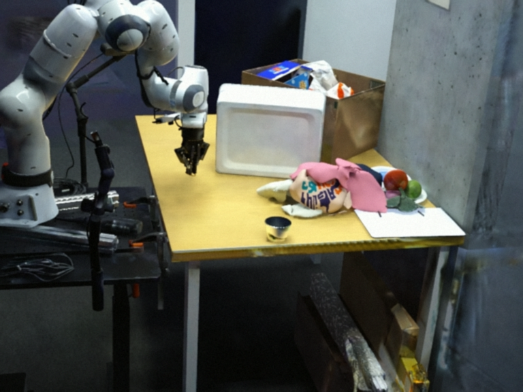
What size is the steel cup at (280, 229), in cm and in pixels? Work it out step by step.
Real size ≈ 7.0 cm
Edges: (265, 229), (289, 229)
Size in the image = 289 − 265 = 24 px
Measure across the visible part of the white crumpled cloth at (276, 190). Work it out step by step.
Real size ≈ 6.6 cm
Edges: (275, 181), (279, 201)
Size in the image = √((279 − 275)² + (201 − 181)²) = 20 px
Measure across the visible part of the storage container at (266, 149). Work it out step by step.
Real size ≈ 36.7 cm
Edges: (215, 127), (321, 136)
Size in the image = √((321 − 215)² + (136 − 127)²) = 106 px
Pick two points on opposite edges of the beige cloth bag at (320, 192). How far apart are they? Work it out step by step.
Real size ≈ 20.3 cm
Edges: (291, 184), (352, 202)
Size in the image = √((352 − 291)² + (202 − 184)²) = 64 px
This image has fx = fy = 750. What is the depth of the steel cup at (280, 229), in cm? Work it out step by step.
Depth = focal length × real size / size in the image = 750 × 7.0 / 24 = 218.8 cm
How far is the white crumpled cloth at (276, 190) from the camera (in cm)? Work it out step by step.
Depth = focal length × real size / size in the image = 750 × 6.6 / 20 = 247.5 cm
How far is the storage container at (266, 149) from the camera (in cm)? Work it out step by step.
Depth = focal length × real size / size in the image = 750 × 36.7 / 106 = 259.7 cm
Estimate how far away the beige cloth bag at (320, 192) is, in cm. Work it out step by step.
Depth = focal length × real size / size in the image = 750 × 20.3 / 64 = 237.9 cm
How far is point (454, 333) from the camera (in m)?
2.480
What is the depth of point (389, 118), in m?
2.848
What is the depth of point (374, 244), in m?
2.255
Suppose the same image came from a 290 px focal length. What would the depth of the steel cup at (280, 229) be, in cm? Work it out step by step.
Depth = focal length × real size / size in the image = 290 × 7.0 / 24 = 84.6 cm
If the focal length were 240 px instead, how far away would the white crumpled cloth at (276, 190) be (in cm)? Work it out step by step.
Depth = focal length × real size / size in the image = 240 × 6.6 / 20 = 79.2 cm
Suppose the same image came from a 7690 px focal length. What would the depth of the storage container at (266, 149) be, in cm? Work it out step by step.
Depth = focal length × real size / size in the image = 7690 × 36.7 / 106 = 2662.5 cm
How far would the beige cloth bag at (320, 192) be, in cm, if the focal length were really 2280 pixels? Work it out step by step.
Depth = focal length × real size / size in the image = 2280 × 20.3 / 64 = 723.2 cm
